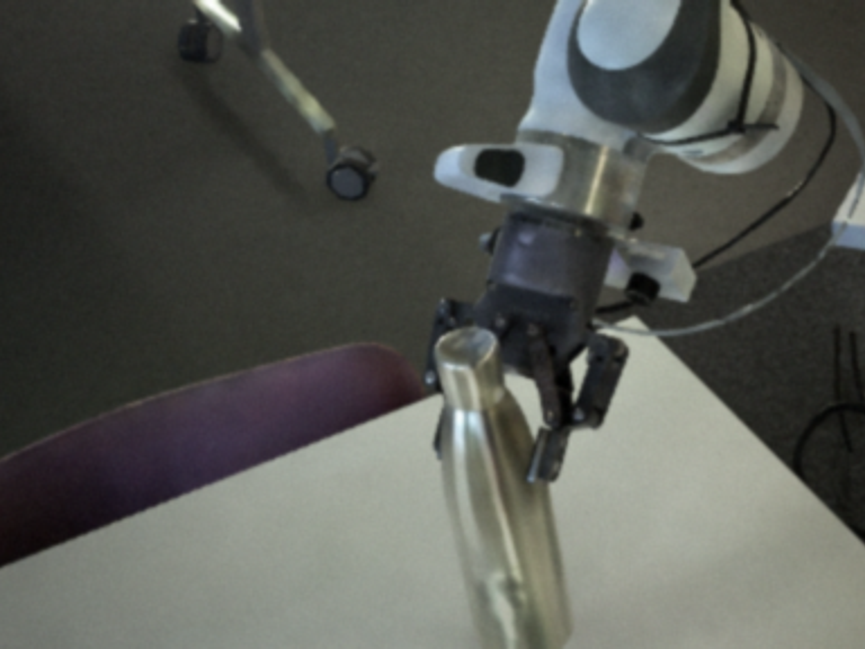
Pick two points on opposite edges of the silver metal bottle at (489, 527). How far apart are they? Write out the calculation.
True span: about 6.7 cm
Endpoints: (453, 535), (553, 515)
Apparent span = sqrt((553 - 453)^2 + (535 - 515)^2) = 102 px
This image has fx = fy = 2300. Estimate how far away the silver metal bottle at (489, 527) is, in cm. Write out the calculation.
Distance from the camera = focal length * true span / apparent span = 2300 * 6.7 / 102 = 151.1 cm
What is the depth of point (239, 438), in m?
1.927
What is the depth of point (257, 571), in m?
1.725
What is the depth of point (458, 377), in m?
1.429
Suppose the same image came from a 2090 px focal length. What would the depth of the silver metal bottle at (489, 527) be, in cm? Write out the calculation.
Distance from the camera = focal length * true span / apparent span = 2090 * 6.7 / 102 = 137.3 cm
